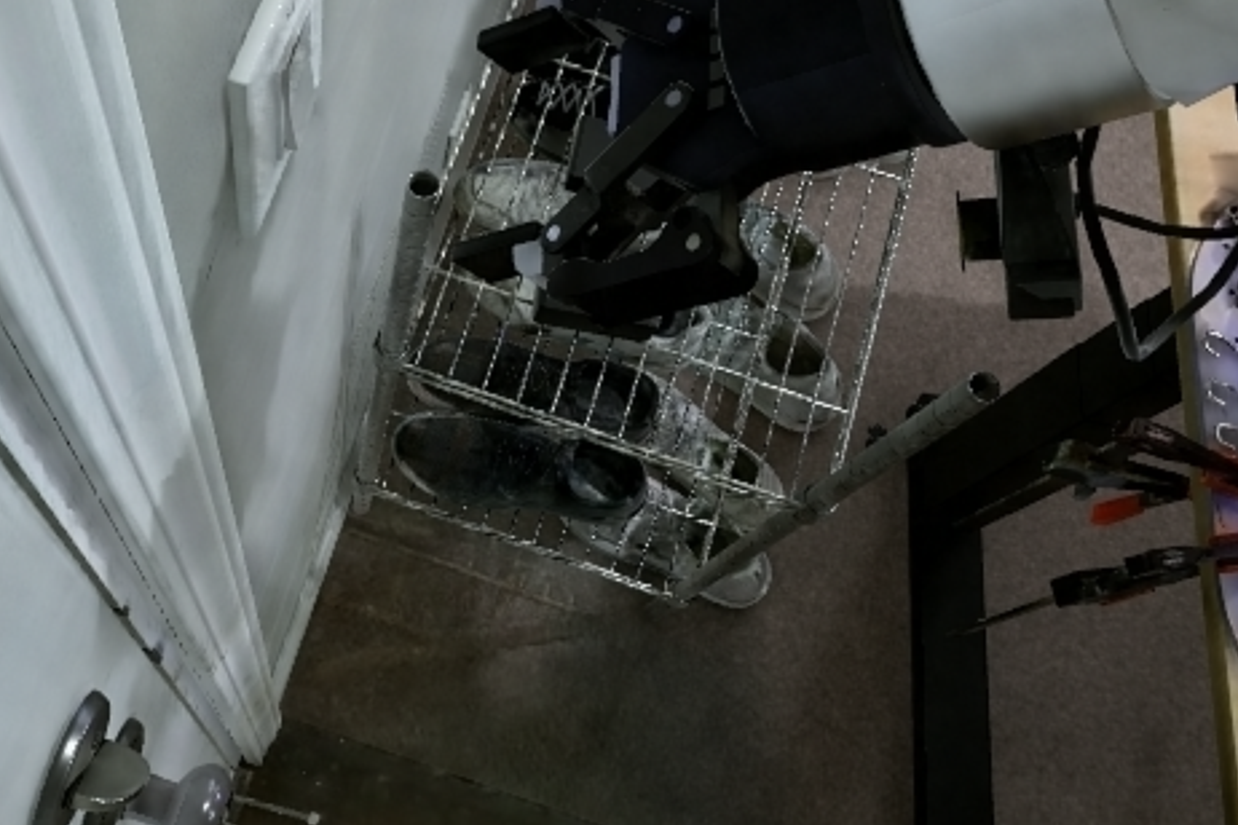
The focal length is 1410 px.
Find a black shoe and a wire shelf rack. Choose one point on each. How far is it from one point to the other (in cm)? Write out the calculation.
Black shoe: at (505, 451), depth ~ 152.5 cm
Wire shelf rack: at (395, 352), depth ~ 117.1 cm
Difference in the image plane ~ 17.0 cm
Depth difference = 152.5 - 117.1 = 35.4 cm
Distance = sqrt(difference in the image plane**2 + depth difference**2) = sqrt(17.0**2 + 35.4**2) = 39.3 cm
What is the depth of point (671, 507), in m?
1.661
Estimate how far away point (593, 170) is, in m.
0.442
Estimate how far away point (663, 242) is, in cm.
41.5
